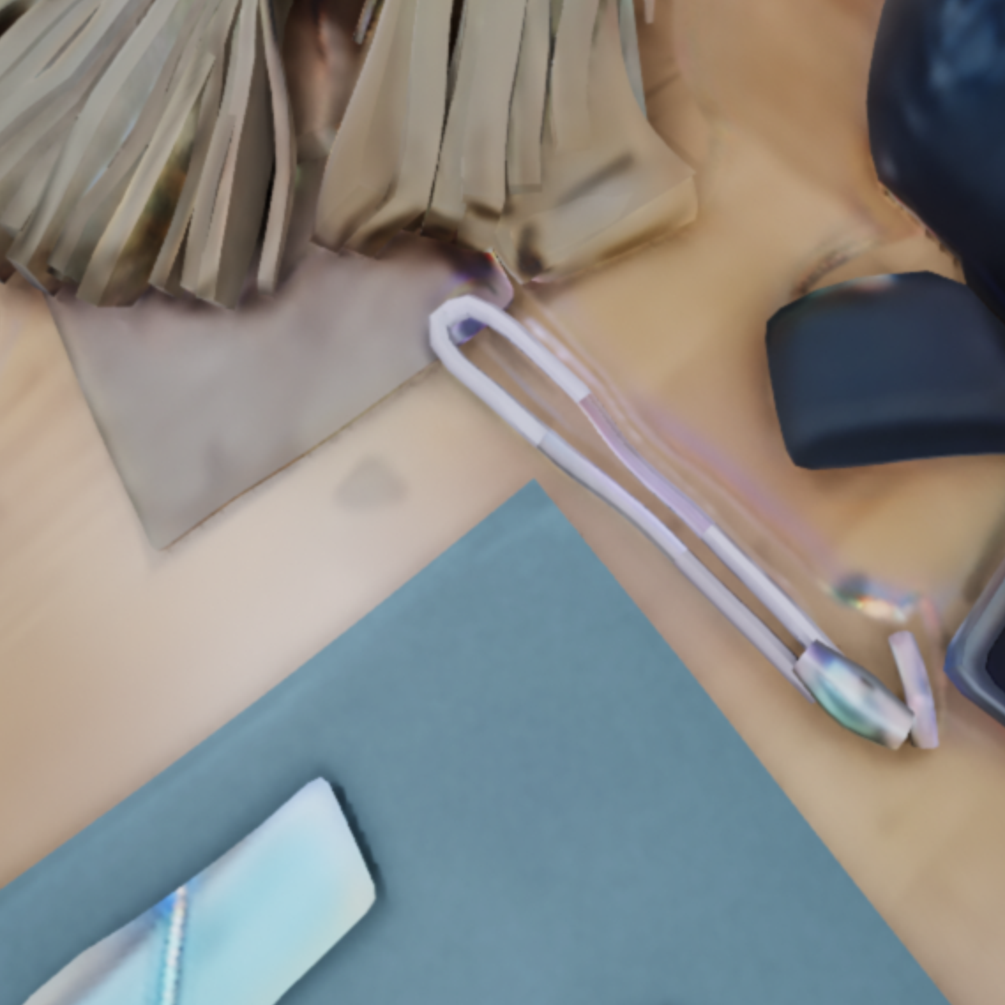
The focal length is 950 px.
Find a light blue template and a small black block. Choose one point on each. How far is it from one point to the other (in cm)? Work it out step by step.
Light blue template: at (209, 1002), depth ≈ 17.3 cm
Small black block: at (910, 403), depth ≈ 20.4 cm
Offset in the image plane ≈ 17.5 cm
Depth offset = 20.4 - 17.3 = 3.1 cm
Total distance = √(offset in the image plane² + depth offset²) = √(17.5² + 3.1²) = 17.8 cm
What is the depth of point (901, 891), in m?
0.183
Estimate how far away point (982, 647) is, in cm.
18.8
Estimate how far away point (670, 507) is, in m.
0.210
